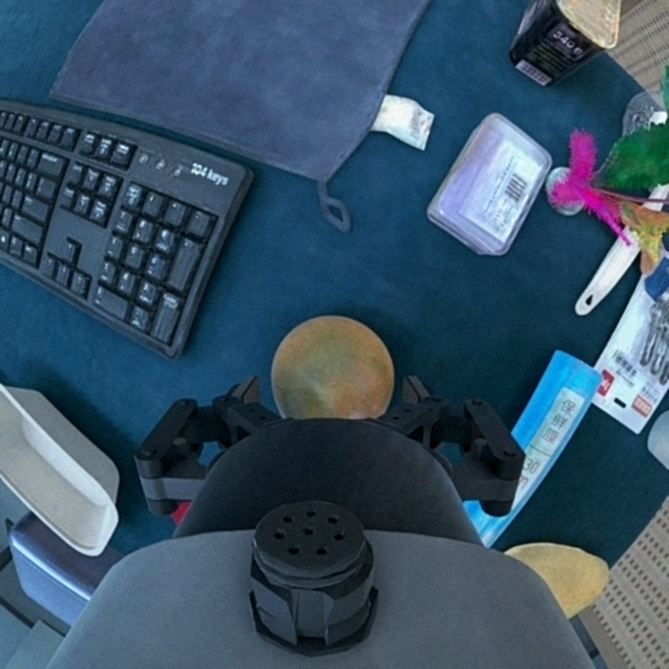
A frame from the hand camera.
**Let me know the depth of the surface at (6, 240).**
~0.205 meters.

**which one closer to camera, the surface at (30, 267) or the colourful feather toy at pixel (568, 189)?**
The colourful feather toy at pixel (568, 189).

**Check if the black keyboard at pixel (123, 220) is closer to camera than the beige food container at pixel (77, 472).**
Yes.

